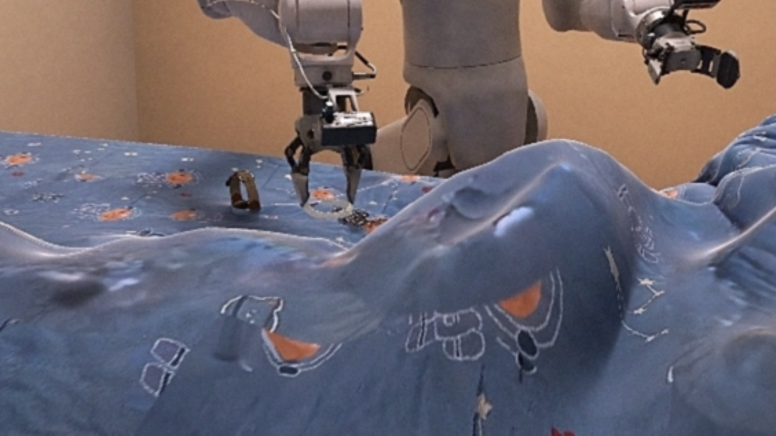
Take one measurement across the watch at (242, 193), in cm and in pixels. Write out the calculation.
Real size ≈ 6.2 cm
Opposite edges: (238, 172), (246, 214)
Apparent size = sqrt((246 - 238)^2 + (214 - 172)^2) = 43 px
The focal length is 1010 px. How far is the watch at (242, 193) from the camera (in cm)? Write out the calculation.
Depth = focal length * real size / apparent size = 1010 * 6.2 / 43 = 145.6 cm
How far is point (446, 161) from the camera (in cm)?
186.4
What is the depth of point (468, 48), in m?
1.794
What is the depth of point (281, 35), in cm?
135.0
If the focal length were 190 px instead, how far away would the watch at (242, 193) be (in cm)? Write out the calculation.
Depth = focal length * real size / apparent size = 190 * 6.2 / 43 = 27.4 cm
